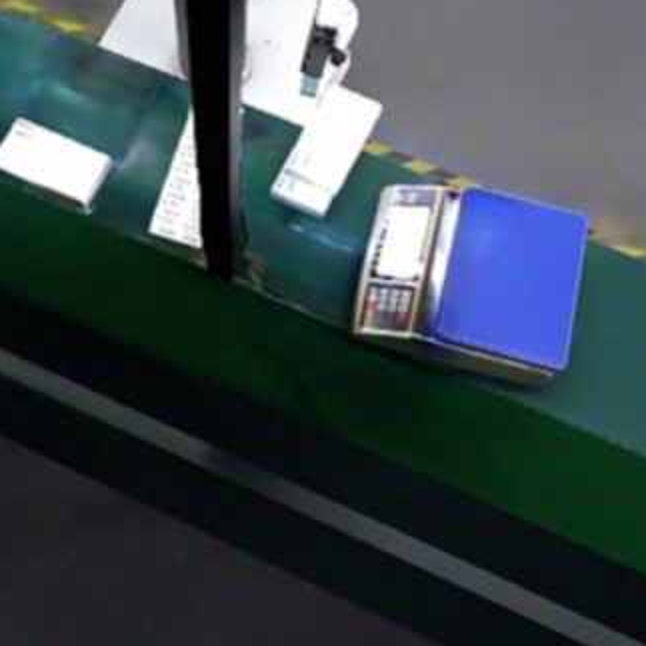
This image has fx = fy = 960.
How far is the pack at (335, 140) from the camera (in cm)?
178.8
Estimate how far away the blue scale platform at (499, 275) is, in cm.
158.5
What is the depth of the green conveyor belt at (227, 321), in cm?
175.8
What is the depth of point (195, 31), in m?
1.061
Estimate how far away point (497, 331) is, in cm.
156.2
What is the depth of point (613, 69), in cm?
272.7
